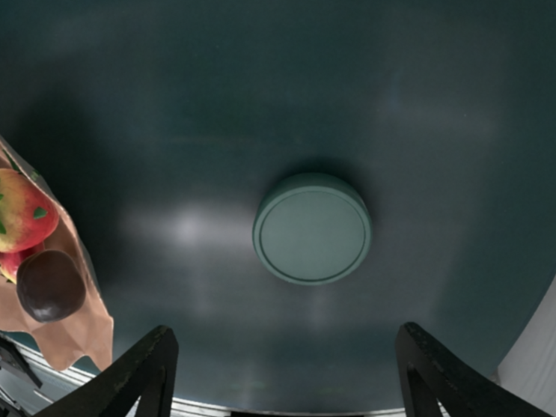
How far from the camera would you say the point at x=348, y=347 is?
25.3 cm.

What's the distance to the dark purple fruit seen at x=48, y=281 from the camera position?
17.2 cm.

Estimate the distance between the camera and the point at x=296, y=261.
19.0 cm.

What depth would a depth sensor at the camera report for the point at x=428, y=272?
21.1 cm.

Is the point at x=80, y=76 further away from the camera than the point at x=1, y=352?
No.

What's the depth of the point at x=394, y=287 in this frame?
21.8 cm.

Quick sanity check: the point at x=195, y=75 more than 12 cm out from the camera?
Yes.

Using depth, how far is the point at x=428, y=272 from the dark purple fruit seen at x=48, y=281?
29.2 cm.

